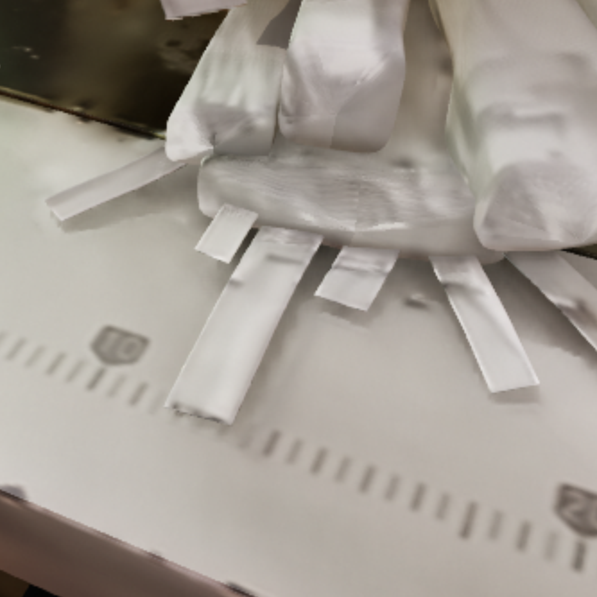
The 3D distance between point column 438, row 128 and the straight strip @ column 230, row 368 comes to 8 centimetres.
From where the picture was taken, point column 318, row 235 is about 20 centimetres away.
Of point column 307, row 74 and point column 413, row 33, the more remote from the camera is point column 413, row 33.
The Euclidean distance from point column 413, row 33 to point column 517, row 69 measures 6 centimetres.
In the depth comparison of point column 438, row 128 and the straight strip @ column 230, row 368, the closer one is the straight strip @ column 230, row 368.
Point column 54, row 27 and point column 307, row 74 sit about 12 centimetres from each other.
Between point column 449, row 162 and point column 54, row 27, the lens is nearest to point column 449, row 162.
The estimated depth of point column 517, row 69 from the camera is 19 centimetres.
